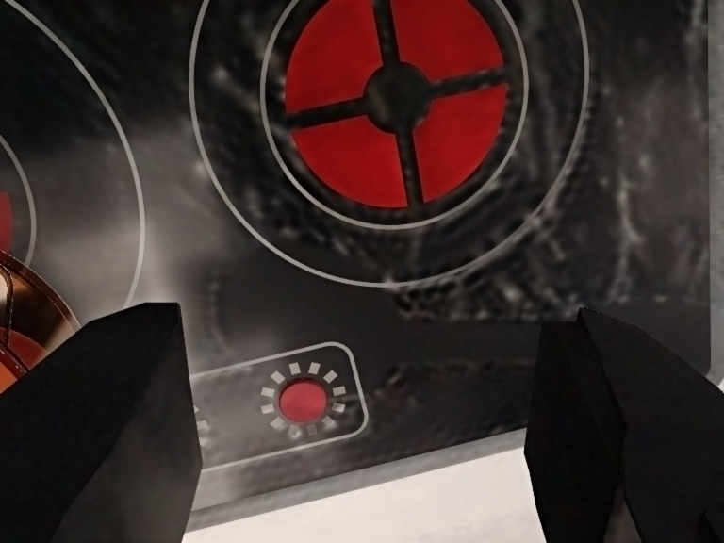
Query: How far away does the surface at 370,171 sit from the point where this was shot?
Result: 15.2 centimetres.
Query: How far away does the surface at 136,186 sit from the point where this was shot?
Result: 14.6 centimetres.
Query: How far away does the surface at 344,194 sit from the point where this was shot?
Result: 15.3 centimetres.
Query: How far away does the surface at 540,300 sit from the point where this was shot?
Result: 17.0 centimetres.
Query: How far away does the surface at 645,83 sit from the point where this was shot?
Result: 15.4 centimetres.
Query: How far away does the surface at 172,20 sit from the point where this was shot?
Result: 13.6 centimetres.
